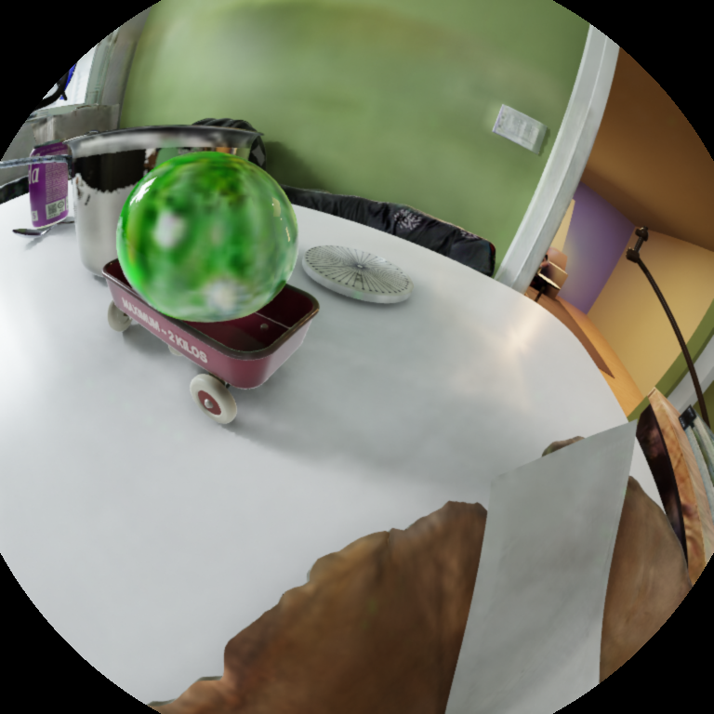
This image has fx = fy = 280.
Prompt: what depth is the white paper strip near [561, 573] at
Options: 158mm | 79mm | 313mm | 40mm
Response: 40mm

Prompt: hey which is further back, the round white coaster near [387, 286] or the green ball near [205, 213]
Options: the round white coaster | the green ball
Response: the round white coaster

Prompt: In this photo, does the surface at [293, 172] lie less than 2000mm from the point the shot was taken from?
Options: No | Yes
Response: Yes

